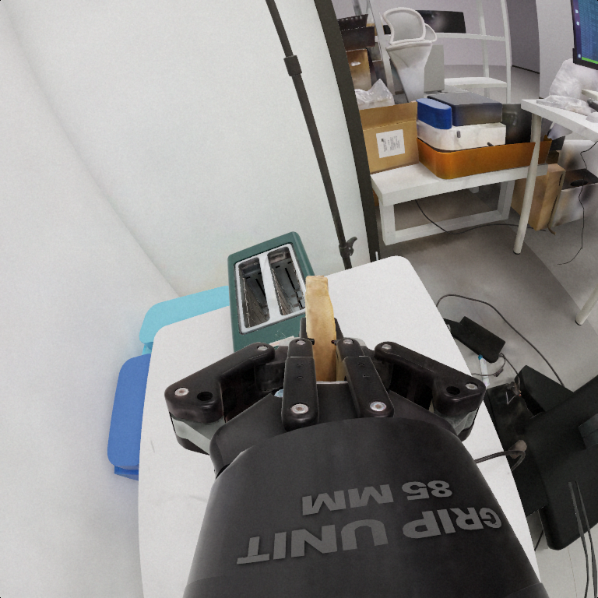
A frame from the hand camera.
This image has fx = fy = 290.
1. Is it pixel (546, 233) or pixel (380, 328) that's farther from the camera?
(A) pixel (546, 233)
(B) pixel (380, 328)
A
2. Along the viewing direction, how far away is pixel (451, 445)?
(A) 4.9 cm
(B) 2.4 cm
A
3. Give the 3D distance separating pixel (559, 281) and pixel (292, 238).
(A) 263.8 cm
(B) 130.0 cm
B
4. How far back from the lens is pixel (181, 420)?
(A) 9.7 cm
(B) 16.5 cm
A
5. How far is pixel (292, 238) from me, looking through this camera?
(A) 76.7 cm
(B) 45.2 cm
B
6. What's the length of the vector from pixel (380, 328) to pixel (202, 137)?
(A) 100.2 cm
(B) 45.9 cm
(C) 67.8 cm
C
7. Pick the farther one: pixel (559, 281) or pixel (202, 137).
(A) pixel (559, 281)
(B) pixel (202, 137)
A
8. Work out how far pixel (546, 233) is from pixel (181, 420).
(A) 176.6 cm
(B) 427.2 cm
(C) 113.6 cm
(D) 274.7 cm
A
